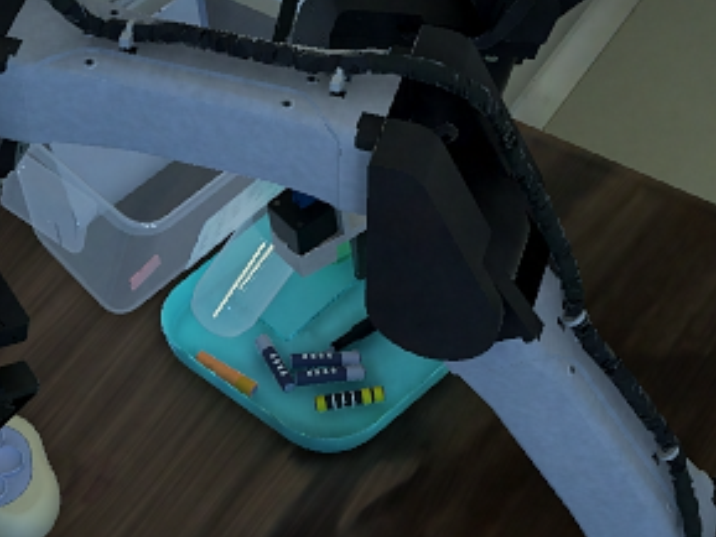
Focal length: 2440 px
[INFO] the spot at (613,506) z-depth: 1.21m
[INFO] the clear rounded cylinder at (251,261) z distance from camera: 1.53m
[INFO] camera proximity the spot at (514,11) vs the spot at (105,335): The spot at (514,11)
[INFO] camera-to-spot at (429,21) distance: 1.37m
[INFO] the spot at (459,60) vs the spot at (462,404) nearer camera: The spot at (459,60)
